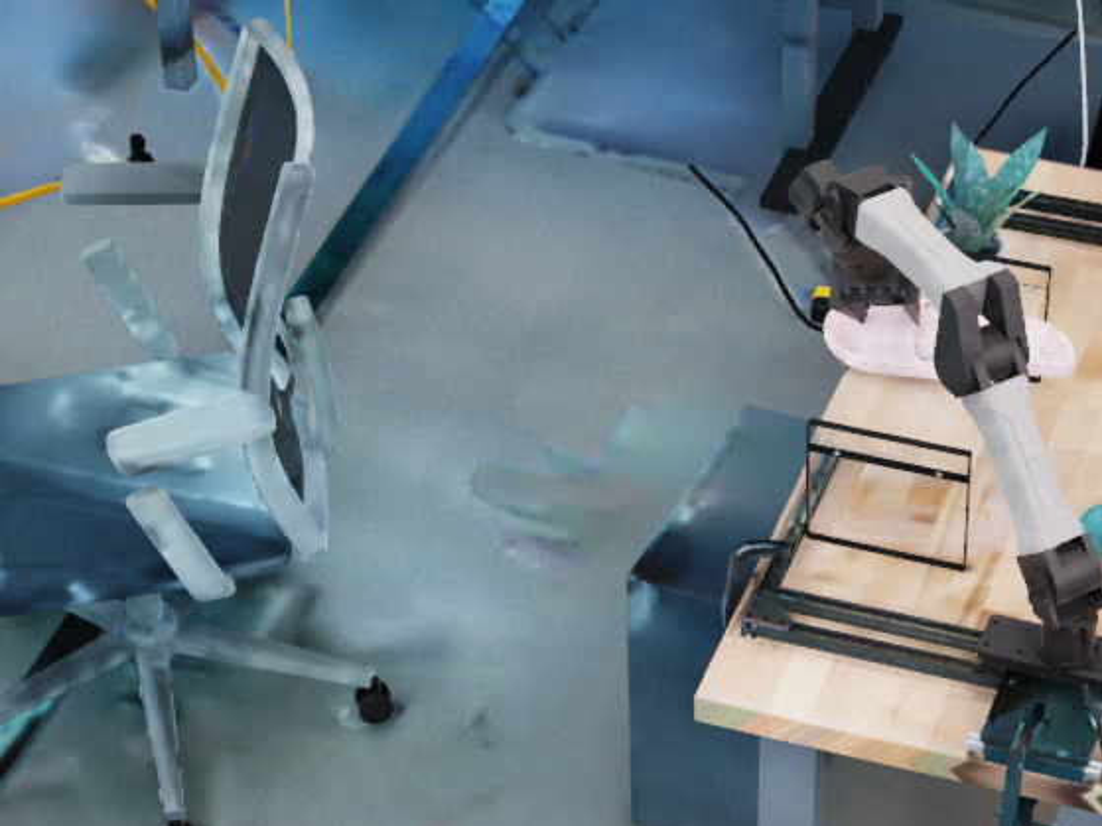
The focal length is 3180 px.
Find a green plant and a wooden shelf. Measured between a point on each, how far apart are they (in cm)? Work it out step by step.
Green plant: at (984, 211), depth ≈ 419.0 cm
Wooden shelf: at (903, 405), depth ≈ 387.4 cm
Offset in the image plane ≈ 29.3 cm
Depth offset = 419.0 - 387.4 = 31.6 cm
Total distance = √(offset in the image plane² + depth offset²) = √(29.3² + 31.6²) = 43.1 cm
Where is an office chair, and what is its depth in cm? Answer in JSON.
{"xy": [131, 523], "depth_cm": 453.1}
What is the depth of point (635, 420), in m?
5.491
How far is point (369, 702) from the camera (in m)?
4.866
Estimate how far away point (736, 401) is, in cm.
553.1
